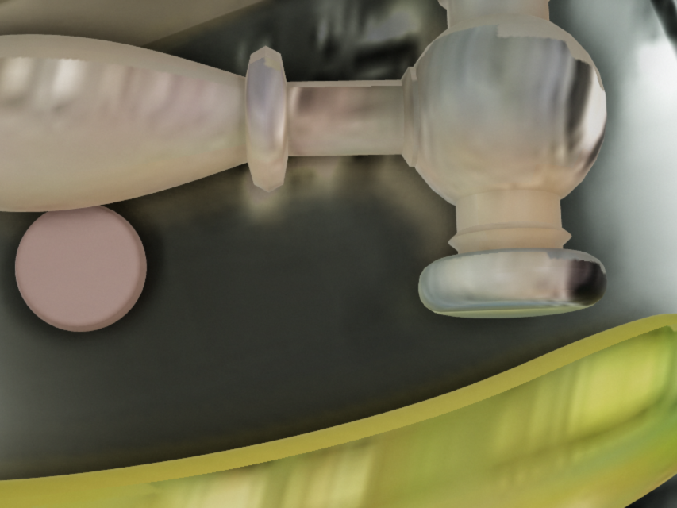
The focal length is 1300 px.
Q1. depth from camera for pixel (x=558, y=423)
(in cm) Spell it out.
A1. twenty-three centimetres

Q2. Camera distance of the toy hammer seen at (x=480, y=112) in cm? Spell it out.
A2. twenty-three centimetres

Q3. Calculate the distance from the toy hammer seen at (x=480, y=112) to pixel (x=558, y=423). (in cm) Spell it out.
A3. six centimetres

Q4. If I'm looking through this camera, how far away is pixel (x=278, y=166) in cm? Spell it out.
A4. twenty-four centimetres

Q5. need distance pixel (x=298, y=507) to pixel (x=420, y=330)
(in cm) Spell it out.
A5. five centimetres

